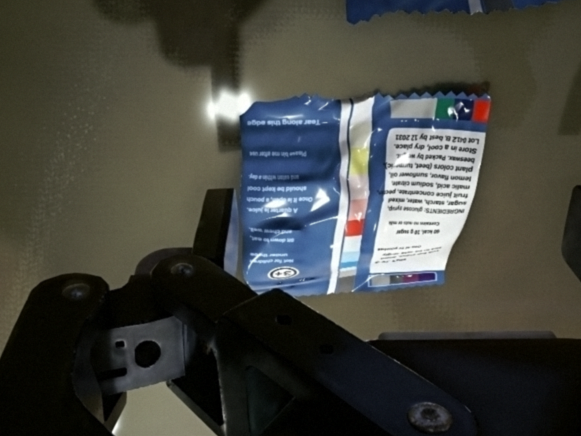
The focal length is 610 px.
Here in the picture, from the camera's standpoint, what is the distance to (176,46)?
149 millimetres

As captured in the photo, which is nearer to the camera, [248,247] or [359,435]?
[359,435]

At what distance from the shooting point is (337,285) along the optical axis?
21.2 cm

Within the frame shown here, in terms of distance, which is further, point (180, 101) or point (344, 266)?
point (344, 266)

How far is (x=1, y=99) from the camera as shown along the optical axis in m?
0.16

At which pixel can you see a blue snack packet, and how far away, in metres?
[392, 179], 0.170 metres

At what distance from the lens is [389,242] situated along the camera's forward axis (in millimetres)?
182

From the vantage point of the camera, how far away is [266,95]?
160mm

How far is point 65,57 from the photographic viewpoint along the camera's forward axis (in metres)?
0.15

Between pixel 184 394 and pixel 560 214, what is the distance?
136mm

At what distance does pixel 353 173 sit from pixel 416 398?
9.8cm

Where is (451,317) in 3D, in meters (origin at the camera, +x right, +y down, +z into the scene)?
(0.060, 0.037, 0.230)

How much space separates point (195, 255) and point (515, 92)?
9.9 centimetres

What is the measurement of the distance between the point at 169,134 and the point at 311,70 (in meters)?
0.04

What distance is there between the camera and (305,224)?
17.6cm

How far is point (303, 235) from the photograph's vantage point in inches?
7.02

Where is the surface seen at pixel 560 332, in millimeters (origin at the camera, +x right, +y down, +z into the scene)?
(106, 45, 240)
